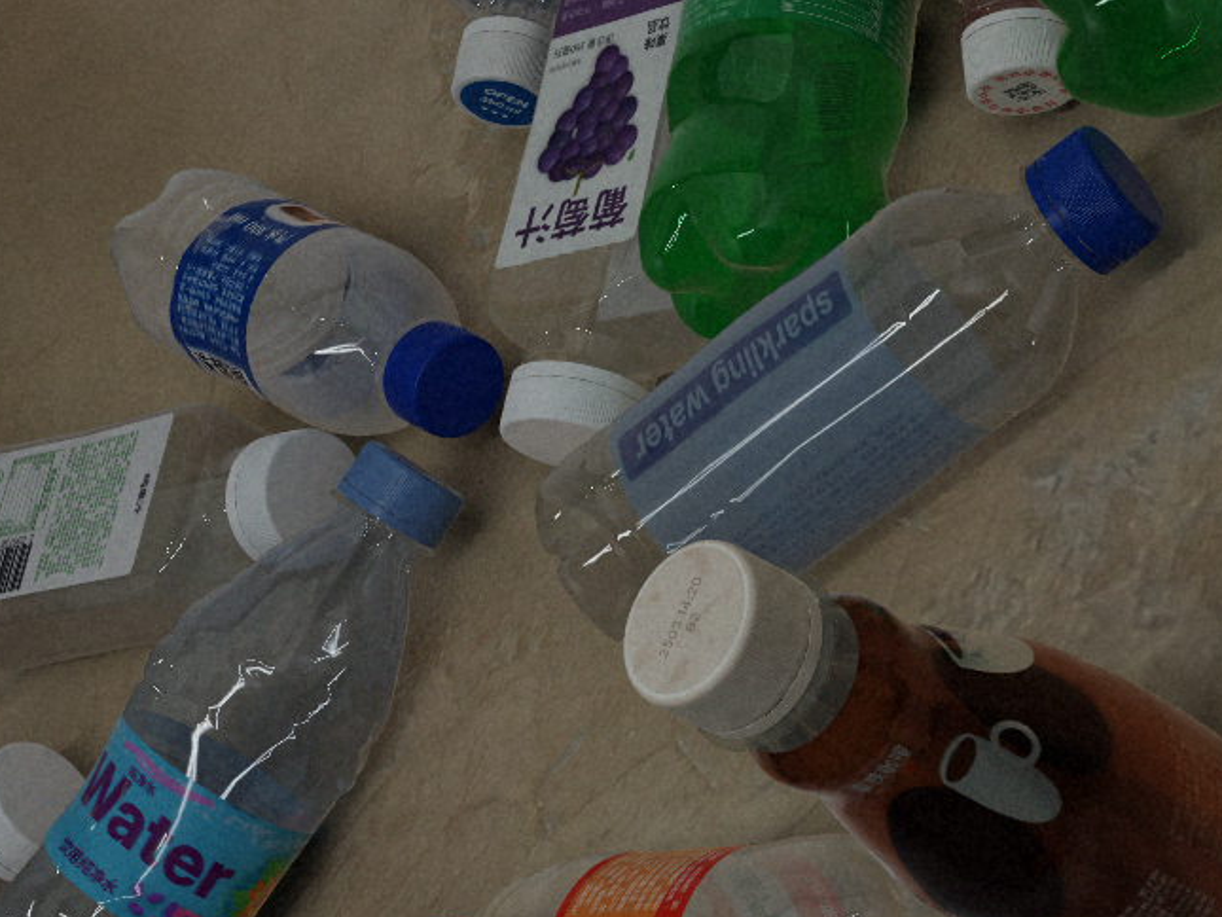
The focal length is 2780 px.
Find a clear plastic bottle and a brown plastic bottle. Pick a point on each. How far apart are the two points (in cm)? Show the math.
Clear plastic bottle: at (946, 287), depth ≈ 63.1 cm
Brown plastic bottle: at (1164, 827), depth ≈ 52.3 cm
Gap across the image ≈ 11.0 cm
Depth gap = 63.1 - 52.3 = 10.8 cm
Total distance = √(gap across the image² + depth gap²) = √(11.0² + 10.8²) = 15.4 cm
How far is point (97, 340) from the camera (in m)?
0.95
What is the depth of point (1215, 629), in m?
0.61
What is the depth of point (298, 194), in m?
0.91
